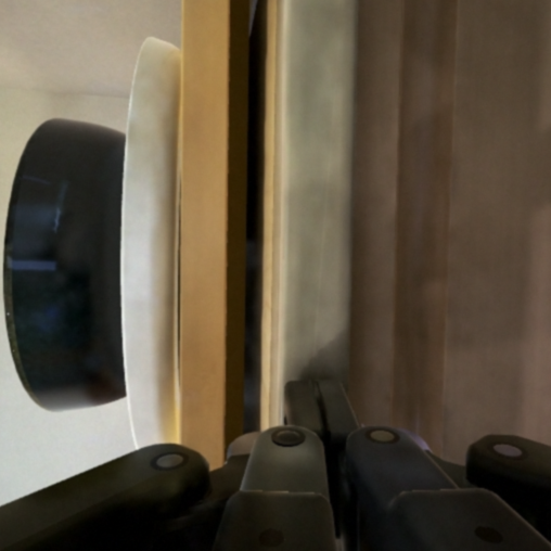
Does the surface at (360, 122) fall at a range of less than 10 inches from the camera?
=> Yes
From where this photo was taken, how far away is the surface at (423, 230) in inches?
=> 6.7 inches
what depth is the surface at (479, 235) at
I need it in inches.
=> 6.5 inches
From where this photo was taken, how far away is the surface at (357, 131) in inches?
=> 6.1 inches
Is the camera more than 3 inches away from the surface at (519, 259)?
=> Yes
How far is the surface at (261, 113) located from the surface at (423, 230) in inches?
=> 3.4 inches
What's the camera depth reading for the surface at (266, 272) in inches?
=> 6.6 inches
